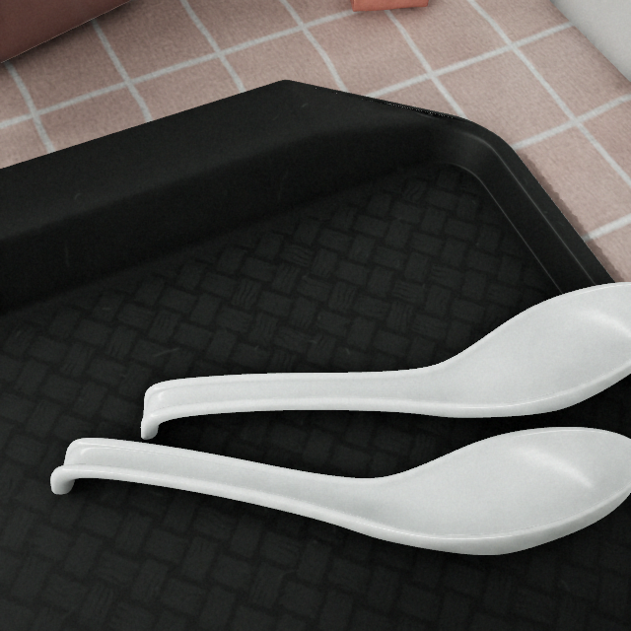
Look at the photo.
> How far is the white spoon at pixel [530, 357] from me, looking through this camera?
9.2 inches
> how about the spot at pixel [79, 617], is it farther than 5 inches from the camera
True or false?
True
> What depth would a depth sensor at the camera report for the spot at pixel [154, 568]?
8.0 inches
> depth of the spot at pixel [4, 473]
8.4 inches
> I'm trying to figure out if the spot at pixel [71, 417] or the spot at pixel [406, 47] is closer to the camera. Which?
The spot at pixel [71, 417]
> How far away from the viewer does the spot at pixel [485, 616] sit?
7.9 inches
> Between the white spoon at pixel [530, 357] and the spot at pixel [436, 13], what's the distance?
6.7 inches
